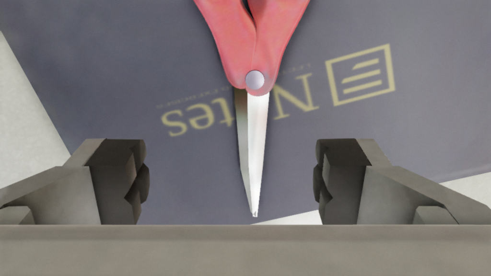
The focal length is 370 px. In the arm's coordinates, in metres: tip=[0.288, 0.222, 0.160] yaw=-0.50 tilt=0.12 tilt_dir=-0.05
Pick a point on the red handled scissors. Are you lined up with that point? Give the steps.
Red handled scissors: pixel (229, 23)
Spot straight below the gripper: (216, 75)
Gap right in the picture ≈ 0.007 m
Gap up in the picture ≈ 0.028 m
Picture right, in the arm's axes = (cos(yaw), sin(yaw)) = (cos(-0.50), sin(-0.50)) = (0.878, -0.479)
Picture up, in the arm's axes = (-sin(yaw), cos(yaw)) = (0.479, 0.878)
Move = gap right × picture right + gap up × picture up = 0.007 × (0.878, -0.479) + 0.028 × (0.479, 0.878) = (0.020, 0.021) m
Goal = tip + move = (0.288, 0.222) + (0.020, 0.021) = (0.308, 0.243) m
Length of the move = √(0.020² + 0.021²) = 0.029 m
Lined up (within 0.02 m)? 0.029 ≥ 0.02, so no
